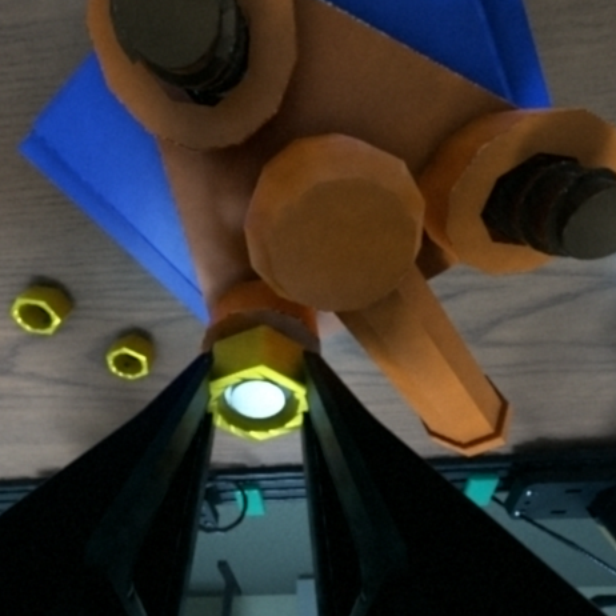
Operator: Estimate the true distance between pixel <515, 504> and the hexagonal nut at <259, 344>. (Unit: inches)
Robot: Roughly 15.0in
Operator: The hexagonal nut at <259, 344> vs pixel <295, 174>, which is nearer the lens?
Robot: Pixel <295, 174>
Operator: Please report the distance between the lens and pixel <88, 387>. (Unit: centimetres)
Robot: Roughly 24.6cm
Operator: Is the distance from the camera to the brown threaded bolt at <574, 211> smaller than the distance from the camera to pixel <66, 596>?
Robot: No
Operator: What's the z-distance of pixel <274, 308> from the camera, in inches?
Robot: Roughly 3.6in
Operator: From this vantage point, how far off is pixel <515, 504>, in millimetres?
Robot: Roughly 347mm
